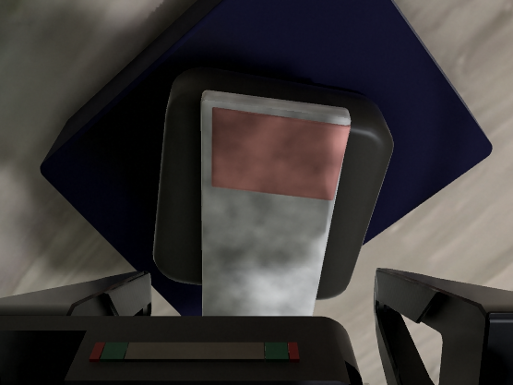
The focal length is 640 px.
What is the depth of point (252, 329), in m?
0.11
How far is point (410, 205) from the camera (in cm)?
27.5
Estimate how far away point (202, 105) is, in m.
0.21
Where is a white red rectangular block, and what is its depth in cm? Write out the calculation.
Location: (253, 188)
Edges: (201, 203), (334, 203)
Size in the image = 334 - 201 = 133 px
Physical size: about 4.8 cm
Distance = focal length * physical size / size in the image = 640 * 4.8 / 133 = 23.1 cm
